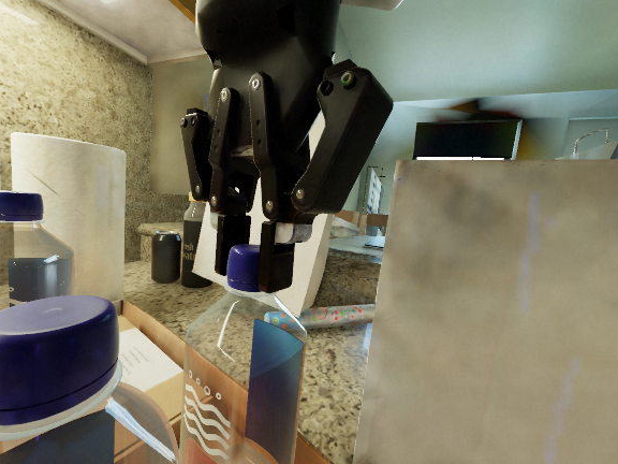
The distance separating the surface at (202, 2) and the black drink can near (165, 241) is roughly 0.556 metres.
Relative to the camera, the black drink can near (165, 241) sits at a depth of 0.567 metres.
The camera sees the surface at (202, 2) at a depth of 0.109 metres.
